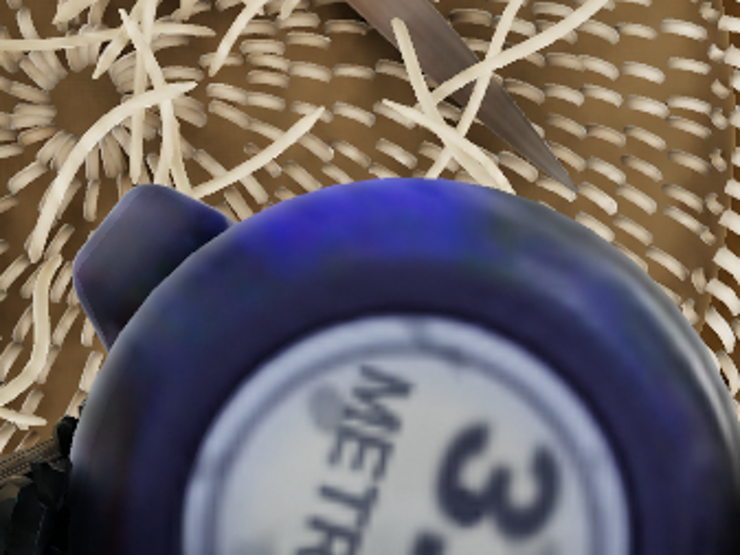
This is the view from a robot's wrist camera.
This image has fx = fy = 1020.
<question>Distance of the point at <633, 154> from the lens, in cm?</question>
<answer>The point at <633, 154> sits about 16.9 cm away.</answer>
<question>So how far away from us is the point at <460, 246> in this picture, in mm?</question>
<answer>It's roughly 79 mm from the lens.</answer>
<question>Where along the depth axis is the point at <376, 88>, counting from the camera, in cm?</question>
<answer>I'd say 16.8 cm.</answer>
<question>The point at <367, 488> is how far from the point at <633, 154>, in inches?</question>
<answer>approx 4.3 in</answer>
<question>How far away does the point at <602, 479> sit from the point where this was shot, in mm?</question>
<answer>About 76 mm.</answer>
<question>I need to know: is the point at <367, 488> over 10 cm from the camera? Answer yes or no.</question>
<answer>no</answer>
